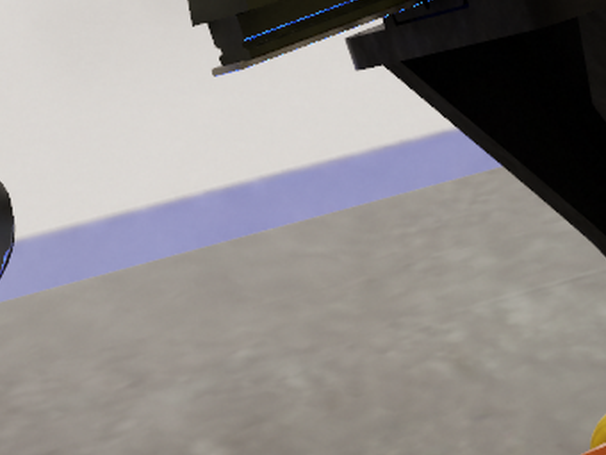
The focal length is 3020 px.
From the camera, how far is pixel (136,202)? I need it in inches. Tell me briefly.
It's roughly 25.0 in from the lens.
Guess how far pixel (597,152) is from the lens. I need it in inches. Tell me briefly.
The depth is 17.7 in.
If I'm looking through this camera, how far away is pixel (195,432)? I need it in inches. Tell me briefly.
Pixel (195,432) sits about 21.9 in away.
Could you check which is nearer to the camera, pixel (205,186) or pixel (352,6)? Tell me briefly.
Pixel (352,6), I think.
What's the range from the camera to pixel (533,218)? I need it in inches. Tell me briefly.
I'd estimate 24.1 in.
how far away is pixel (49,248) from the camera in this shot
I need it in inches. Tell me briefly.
Maybe 24.8 in.
